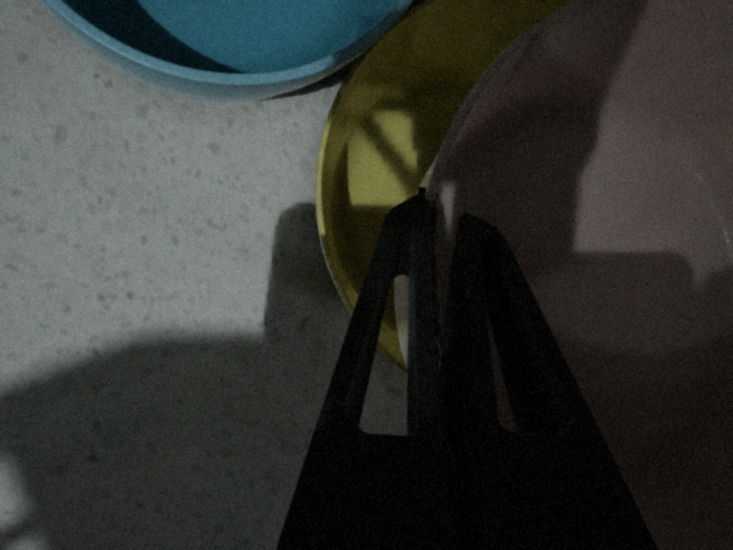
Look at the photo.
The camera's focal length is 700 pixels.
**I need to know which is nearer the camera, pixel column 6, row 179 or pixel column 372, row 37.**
Pixel column 372, row 37, by the look of it.

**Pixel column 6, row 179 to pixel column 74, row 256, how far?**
Somewhere around 2.9 cm.

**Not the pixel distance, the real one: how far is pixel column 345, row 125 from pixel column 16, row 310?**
Approximately 10.9 cm.

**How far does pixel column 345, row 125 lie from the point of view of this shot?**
Somewhere near 20.9 cm.

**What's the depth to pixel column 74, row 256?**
20.7 cm from the camera.

